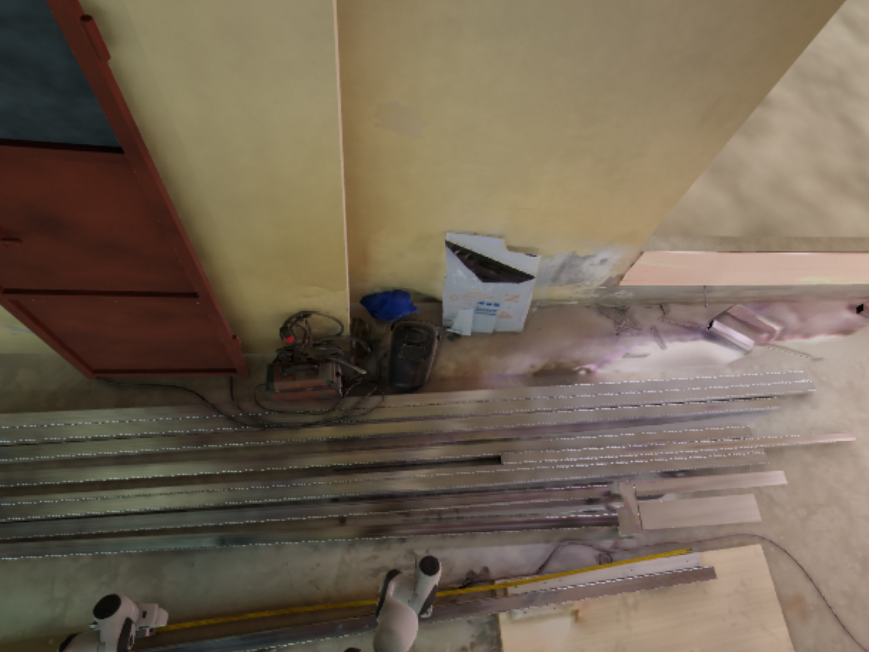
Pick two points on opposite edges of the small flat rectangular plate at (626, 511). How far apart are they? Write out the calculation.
Real size ~ 21.8 cm
Edges: (621, 482), (631, 534)
Apparent size = sqrt((631 - 621)**2 + (534 - 482)**2) = 53 px
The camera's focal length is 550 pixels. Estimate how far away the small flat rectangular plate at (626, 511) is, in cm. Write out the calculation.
Distance = focal length * real size / apparent size = 550 * 21.8 / 53 = 226.2 cm
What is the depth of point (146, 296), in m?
1.688
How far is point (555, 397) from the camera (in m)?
2.510
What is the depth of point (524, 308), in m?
2.531
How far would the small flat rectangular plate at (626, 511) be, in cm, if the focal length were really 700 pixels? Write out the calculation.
Distance = focal length * real size / apparent size = 700 * 21.8 / 53 = 287.9 cm
